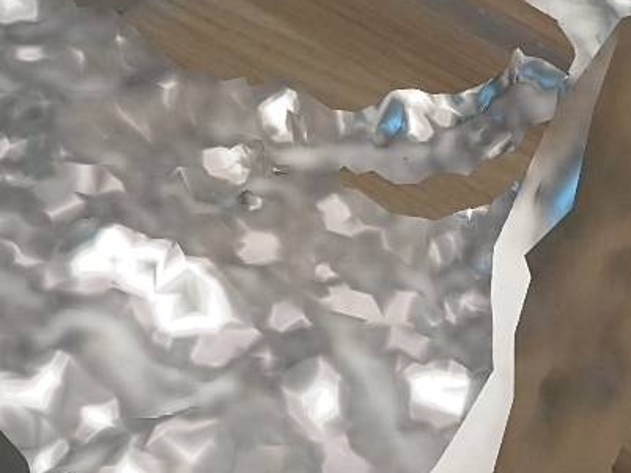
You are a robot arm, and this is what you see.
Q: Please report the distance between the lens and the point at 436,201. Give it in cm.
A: 31 cm
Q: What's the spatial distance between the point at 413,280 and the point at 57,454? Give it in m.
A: 0.07 m
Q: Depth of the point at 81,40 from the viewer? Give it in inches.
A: 8 in
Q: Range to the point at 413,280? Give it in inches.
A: 7 in
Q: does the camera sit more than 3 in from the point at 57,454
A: Yes
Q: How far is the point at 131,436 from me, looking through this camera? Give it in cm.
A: 14 cm
